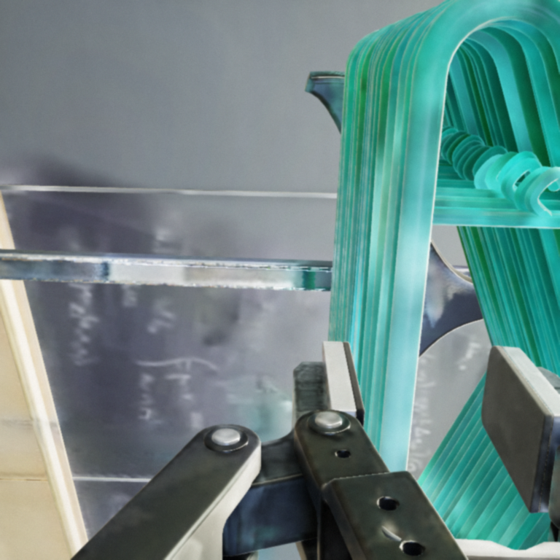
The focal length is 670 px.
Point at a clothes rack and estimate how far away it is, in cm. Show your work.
Pixel: (270, 279)
Edges: (165, 285), (166, 255)
Size in the image = sqrt((166 - 165)^2 + (285 - 255)^2) = 30 px
True size ≈ 3.0 cm
Distance = focal length * true size / size in the image = 670 * 3.0 / 30 = 67.0 cm
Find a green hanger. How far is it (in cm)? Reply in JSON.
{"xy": [403, 393], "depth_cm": 20.5}
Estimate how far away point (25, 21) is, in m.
1.338
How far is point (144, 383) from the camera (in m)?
1.912
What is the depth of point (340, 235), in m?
0.378
